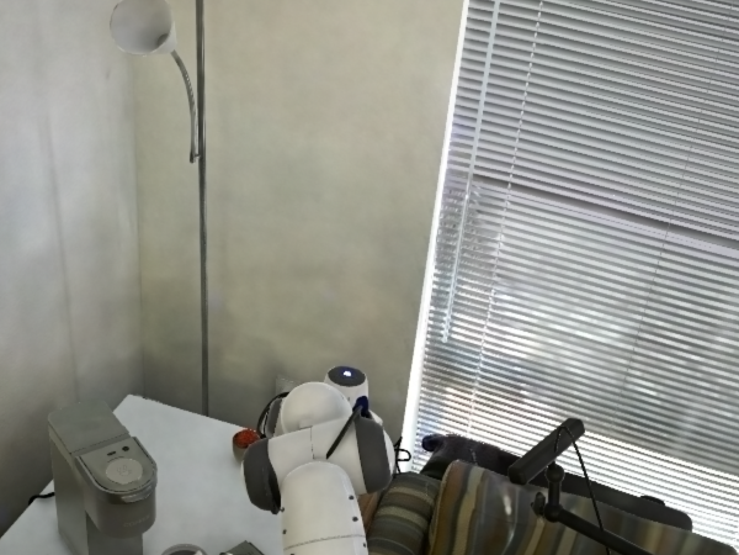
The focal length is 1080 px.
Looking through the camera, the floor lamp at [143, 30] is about 7 feet away.
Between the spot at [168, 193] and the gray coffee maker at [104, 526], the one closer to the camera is the gray coffee maker at [104, 526].
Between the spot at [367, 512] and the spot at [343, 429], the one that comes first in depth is the spot at [343, 429].
